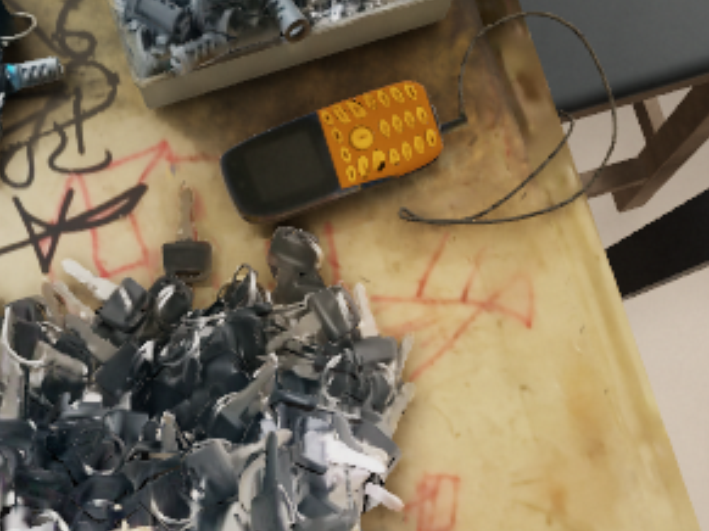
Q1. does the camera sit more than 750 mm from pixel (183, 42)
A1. Nope.

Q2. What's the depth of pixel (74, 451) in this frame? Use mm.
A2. About 464 mm.

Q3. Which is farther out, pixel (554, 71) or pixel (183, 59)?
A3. Pixel (554, 71).

